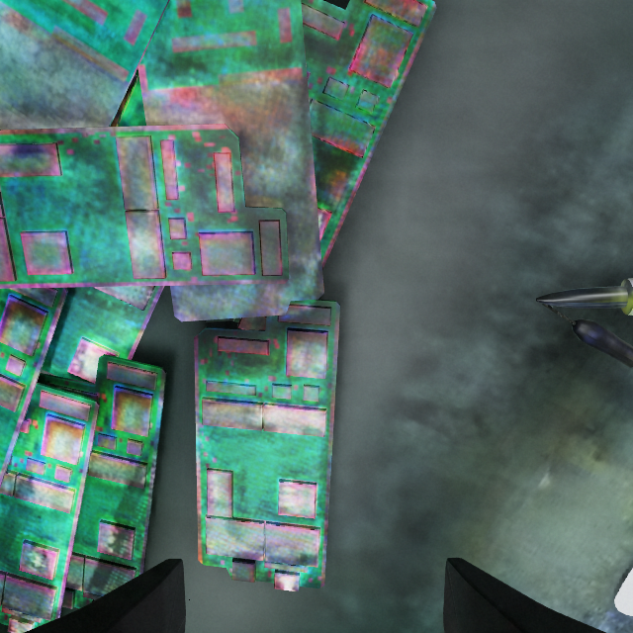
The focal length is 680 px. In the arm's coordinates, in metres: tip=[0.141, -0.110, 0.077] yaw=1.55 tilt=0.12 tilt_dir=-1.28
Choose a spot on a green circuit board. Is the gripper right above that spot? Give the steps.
Green circuit board: pixel (259, 485)
Spot straight below the gripper: (344, 429)
Gap right in the picture ≈ -0.025 m
Gap up in the picture ≈ -0.018 m
Picture right, in the arm's axes = (cos(yaw), sin(yaw)) = (cos(1.55), sin(1.55)) = (0.021, 1.000)
Picture up, in the arm's axes = (-sin(yaw), cos(yaw)) = (-1.000, 0.021)
Move = gap right × picture right + gap up × picture up = -0.025 × (0.021, 1.000) + (-0.018) × (-1.000, 0.021) = (0.017, -0.025) m
Target = tip + move = (0.141, -0.110) + (0.017, -0.025) = (0.158, -0.135) m
Length of the move = √(0.017² + (-0.025)²) = 0.030 m
Lined up (within 0.02 m)? 0.030 ≥ 0.02, so no
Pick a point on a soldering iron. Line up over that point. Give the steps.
Soldering iron: pixel (598, 334)
Spot straight below the gripper: (344, 429)
Gap right in the picture ≈ 0.059 m
Gap up in the picture ≈ 0.036 m
Picture right, in the arm's axes = (cos(yaw), sin(yaw)) = (cos(1.55), sin(1.55)) = (0.021, 1.000)
Picture up, in the arm's axes = (-sin(yaw), cos(yaw)) = (-1.000, 0.021)
Move = gap right × picture right + gap up × picture up = 0.059 × (0.021, 1.000) + 0.036 × (-1.000, 0.021) = (-0.035, 0.060) m
Target = tip + move = (0.141, -0.110) + (-0.035, 0.060) = (0.106, -0.050) m
Length of the move = √((-0.035)² + 0.060²) = 0.069 m
Lined up before the move (within 0.02 m)? 0.069 ≥ 0.02, so no
